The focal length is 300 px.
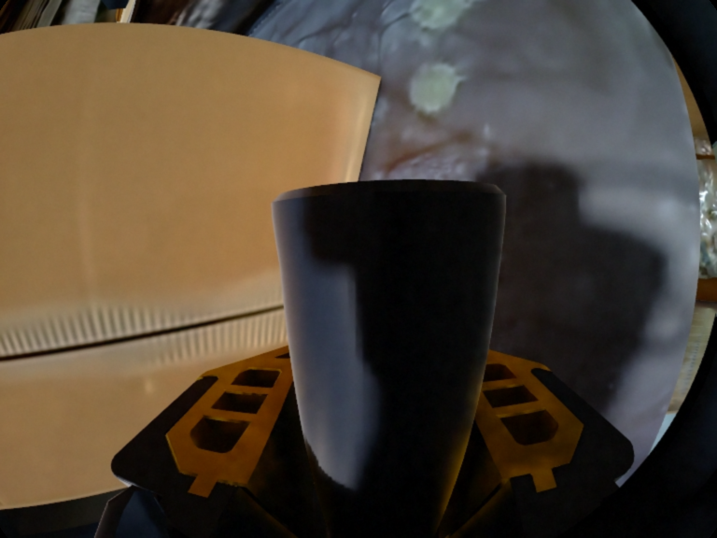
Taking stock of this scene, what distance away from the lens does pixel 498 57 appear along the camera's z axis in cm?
12.4

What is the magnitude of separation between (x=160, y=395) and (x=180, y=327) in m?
0.057

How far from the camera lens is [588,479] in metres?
0.029

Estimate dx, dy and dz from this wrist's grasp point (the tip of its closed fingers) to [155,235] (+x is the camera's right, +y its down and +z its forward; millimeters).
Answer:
(-109, -44, 35)

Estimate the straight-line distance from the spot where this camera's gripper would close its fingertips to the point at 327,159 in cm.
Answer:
13.3

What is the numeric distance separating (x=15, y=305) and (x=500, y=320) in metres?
0.260

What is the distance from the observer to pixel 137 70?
0.094 m

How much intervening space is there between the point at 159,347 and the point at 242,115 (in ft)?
0.468

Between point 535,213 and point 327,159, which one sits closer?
point 535,213

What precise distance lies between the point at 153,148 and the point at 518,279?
19.2 cm

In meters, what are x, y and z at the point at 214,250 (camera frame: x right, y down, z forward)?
(-0.082, -0.010, 0.159)

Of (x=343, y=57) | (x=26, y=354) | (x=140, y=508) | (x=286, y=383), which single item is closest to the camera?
(x=140, y=508)

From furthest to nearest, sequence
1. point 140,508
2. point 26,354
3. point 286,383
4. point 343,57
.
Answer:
point 343,57 → point 26,354 → point 286,383 → point 140,508

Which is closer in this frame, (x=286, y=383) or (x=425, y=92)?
(x=286, y=383)

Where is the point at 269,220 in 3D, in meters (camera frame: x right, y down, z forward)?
(-0.054, -0.029, 0.177)

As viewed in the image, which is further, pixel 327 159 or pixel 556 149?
pixel 327 159

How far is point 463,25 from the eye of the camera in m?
0.132

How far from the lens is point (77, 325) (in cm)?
11.2

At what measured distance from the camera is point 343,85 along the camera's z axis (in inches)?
6.57

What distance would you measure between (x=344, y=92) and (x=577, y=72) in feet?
0.446

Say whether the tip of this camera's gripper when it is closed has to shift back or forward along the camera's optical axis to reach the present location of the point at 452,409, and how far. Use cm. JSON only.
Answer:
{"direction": "back", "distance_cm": 6.4}

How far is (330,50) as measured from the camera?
0.699 ft

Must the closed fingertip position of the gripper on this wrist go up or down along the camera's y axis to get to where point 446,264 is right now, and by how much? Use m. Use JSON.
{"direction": "up", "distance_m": 0.027}

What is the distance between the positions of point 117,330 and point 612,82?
28.2 cm

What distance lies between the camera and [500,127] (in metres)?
0.134

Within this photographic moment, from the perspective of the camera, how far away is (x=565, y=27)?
9.3 centimetres

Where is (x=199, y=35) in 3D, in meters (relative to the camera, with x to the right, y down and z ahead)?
(-0.078, -0.115, 0.104)
